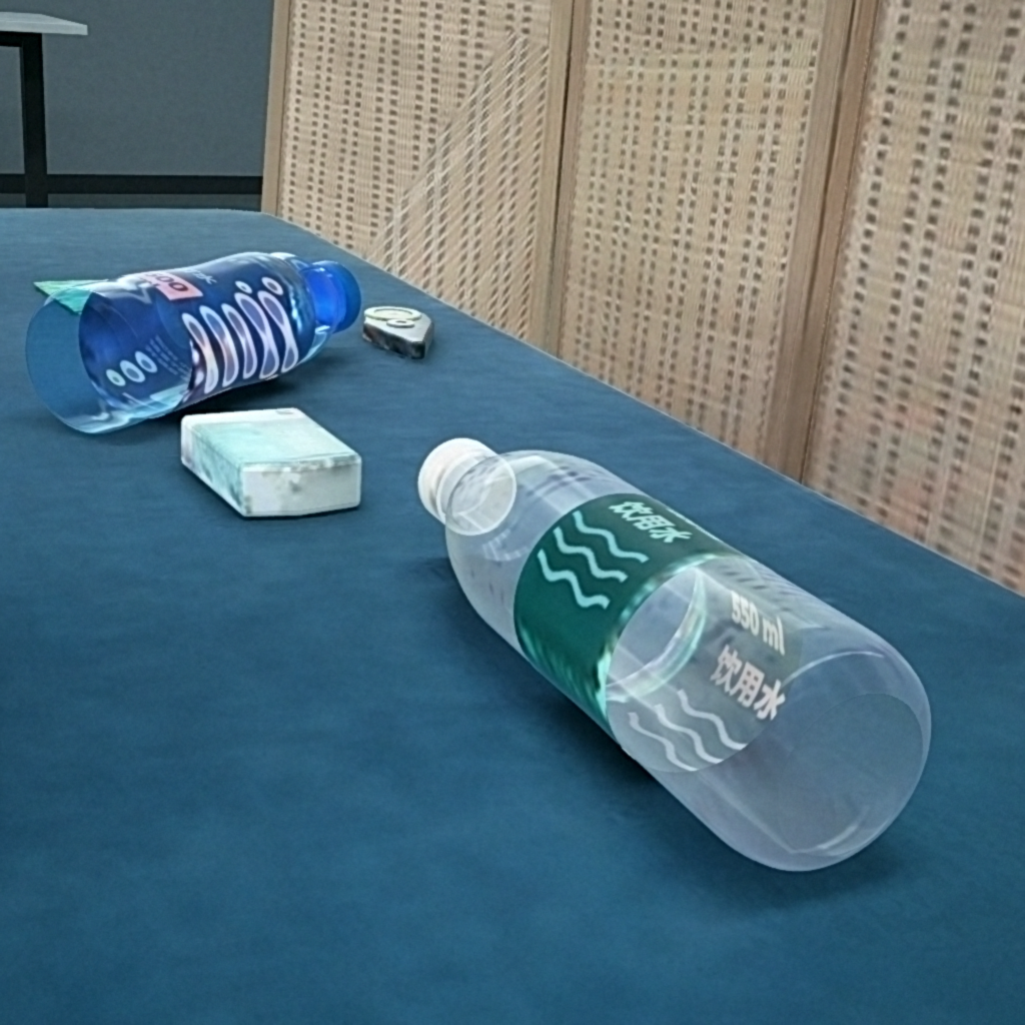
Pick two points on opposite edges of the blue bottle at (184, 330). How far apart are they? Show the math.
Real span ≈ 6.4 cm
Edge pixels: (172, 269), (200, 401)
Span in pixels = √((200 - 172)² + (401 - 269)²) = 135 px
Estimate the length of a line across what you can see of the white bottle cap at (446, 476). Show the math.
Real span ≈ 3.1 cm
Edge pixels: (424, 506), (474, 440)
Span in pixels = √((474 - 424)² + (506 - 440)²) = 83 px
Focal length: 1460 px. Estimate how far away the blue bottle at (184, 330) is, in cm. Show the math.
Depth = focal length × real span / span in pixels = 1460 × 6.4 / 135 = 69.2 cm
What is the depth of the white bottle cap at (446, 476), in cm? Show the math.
Depth = focal length × real span / span in pixels = 1460 × 3.1 / 83 = 54.5 cm
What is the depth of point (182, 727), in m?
0.421
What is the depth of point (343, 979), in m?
0.320
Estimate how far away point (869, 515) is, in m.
1.035
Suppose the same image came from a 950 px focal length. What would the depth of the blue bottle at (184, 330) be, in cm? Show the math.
Depth = focal length × real span / span in pixels = 950 × 6.4 / 135 = 45.0 cm
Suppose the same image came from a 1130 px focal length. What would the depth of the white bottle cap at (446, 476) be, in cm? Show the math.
Depth = focal length × real span / span in pixels = 1130 × 3.1 / 83 = 42.2 cm
